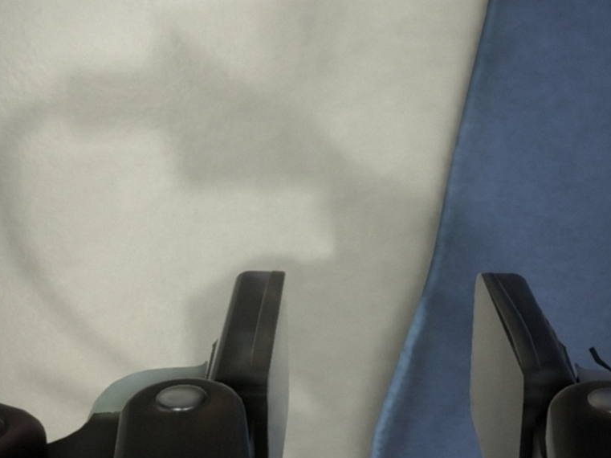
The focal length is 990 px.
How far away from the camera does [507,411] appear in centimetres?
11.2

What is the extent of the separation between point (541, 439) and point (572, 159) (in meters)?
0.138

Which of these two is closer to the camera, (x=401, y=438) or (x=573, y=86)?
(x=573, y=86)

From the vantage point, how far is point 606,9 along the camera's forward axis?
21.1cm

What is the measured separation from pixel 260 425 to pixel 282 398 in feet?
0.080

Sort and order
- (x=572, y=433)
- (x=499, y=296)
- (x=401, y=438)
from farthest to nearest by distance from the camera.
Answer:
(x=401, y=438), (x=499, y=296), (x=572, y=433)

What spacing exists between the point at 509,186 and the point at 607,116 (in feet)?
0.089

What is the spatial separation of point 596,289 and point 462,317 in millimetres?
34

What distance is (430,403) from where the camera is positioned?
255 millimetres

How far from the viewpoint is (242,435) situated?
0.292 feet

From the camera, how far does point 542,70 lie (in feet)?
0.716

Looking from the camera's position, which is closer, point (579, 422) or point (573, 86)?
point (579, 422)

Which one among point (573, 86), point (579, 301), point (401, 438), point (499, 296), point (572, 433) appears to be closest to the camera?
point (572, 433)

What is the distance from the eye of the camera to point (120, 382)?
4.37 inches

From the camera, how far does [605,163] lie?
225 millimetres

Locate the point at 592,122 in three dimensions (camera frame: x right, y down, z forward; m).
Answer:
(0.065, -0.024, 0.222)

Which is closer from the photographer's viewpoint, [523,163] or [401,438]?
[523,163]

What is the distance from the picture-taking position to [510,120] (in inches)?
8.79

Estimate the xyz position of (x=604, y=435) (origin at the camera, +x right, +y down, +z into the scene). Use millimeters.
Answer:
(27, 18, 87)

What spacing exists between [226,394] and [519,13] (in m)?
0.144

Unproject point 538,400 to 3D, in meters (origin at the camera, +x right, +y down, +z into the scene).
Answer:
(0.024, 0.018, 0.103)

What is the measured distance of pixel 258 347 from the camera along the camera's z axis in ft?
0.365
